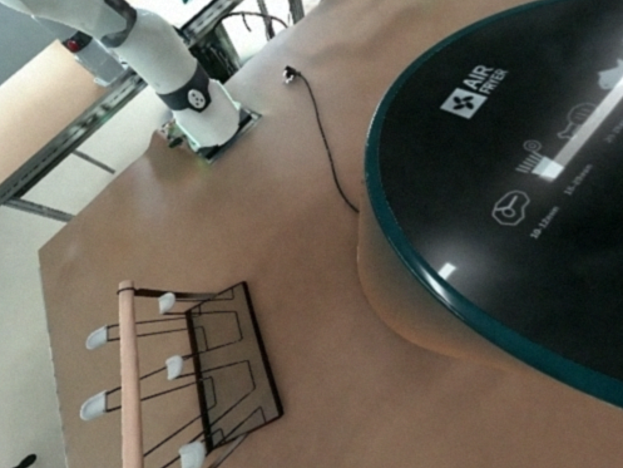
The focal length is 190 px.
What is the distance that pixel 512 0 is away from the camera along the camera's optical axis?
464 millimetres

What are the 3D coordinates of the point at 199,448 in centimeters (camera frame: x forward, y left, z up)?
(16.8, 9.9, -19.1)

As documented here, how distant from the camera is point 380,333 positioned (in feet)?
0.99

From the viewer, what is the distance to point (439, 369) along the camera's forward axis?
27.0 cm

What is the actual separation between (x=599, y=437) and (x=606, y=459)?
20mm

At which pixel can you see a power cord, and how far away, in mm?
(292,72), 551 mm

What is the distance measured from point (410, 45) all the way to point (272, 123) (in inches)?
16.01

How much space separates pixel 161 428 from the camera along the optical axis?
336 millimetres

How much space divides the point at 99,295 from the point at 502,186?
2.450 ft

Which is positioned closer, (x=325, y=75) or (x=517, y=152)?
(x=517, y=152)

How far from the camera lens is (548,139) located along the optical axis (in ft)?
0.29

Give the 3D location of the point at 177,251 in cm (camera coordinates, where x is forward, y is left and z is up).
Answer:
(46.1, 32.3, -4.3)

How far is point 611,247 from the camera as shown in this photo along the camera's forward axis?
0.233 feet

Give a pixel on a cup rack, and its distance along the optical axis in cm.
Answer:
[227,380], 33.4 cm

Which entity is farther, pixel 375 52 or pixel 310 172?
pixel 375 52

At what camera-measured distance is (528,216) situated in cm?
8.1

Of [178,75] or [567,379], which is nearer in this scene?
[567,379]

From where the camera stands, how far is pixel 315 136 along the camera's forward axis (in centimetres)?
47.5

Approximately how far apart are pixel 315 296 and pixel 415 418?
0.699 ft
